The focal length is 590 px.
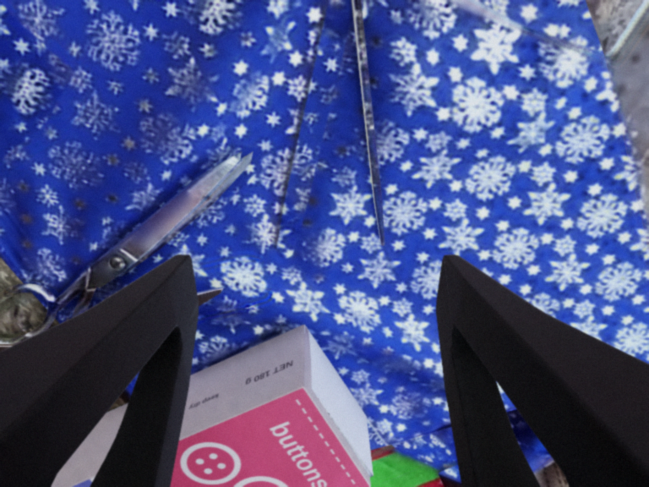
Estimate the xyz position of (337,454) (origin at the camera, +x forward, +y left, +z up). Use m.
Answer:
(0.339, -0.007, -0.120)

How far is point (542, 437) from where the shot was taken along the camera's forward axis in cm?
6.8

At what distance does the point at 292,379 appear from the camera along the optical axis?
323 mm

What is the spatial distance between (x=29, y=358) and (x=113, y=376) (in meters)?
0.012

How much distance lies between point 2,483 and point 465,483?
0.242 feet

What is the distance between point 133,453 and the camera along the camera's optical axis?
9.7cm

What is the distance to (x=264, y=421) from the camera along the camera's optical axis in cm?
32.5

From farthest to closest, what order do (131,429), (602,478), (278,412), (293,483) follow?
(293,483) > (278,412) > (131,429) > (602,478)

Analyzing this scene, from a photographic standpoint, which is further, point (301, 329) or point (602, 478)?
point (301, 329)

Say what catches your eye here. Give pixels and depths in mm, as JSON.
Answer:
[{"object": "thin metal rod", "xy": [368, 111], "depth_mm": 299}]

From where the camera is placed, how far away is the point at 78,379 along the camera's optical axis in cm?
6.6

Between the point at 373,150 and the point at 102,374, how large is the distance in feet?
0.819

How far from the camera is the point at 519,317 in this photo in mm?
81

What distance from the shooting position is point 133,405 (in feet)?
0.331

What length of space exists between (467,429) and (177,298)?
0.054 meters

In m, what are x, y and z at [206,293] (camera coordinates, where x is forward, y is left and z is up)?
(0.336, 0.067, -0.029)

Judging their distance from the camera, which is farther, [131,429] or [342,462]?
[342,462]

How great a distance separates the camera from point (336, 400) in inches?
14.03
